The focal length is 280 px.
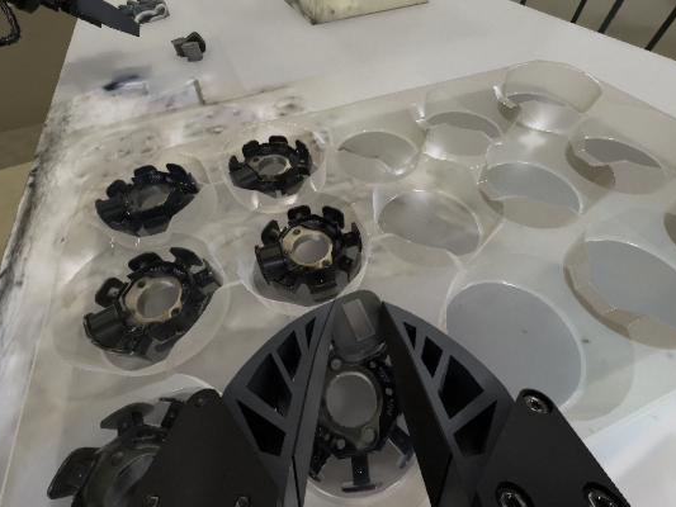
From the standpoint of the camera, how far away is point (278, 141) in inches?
12.08

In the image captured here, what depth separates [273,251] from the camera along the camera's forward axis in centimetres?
21.3

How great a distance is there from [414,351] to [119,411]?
0.564ft

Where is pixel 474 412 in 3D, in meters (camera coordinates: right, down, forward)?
(0.034, 0.040, 0.068)

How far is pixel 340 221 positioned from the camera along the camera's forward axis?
24.4 cm

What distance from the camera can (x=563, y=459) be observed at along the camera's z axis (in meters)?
0.052

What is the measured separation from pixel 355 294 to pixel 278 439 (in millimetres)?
71

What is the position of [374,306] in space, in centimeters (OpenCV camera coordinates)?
(1.7, 2.4, 12.6)

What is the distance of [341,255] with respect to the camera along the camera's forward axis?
0.707ft

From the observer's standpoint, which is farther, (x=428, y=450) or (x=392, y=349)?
(x=392, y=349)

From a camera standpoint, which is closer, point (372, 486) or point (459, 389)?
point (459, 389)

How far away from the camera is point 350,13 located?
1.886 feet

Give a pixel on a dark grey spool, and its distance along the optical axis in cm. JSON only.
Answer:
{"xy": [350, 346], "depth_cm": 11.6}

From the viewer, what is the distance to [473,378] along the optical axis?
0.253 feet

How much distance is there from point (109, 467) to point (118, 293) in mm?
106

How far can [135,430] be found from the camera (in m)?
0.154

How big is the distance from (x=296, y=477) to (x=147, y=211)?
0.257m

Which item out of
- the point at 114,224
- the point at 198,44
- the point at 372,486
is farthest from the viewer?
the point at 198,44
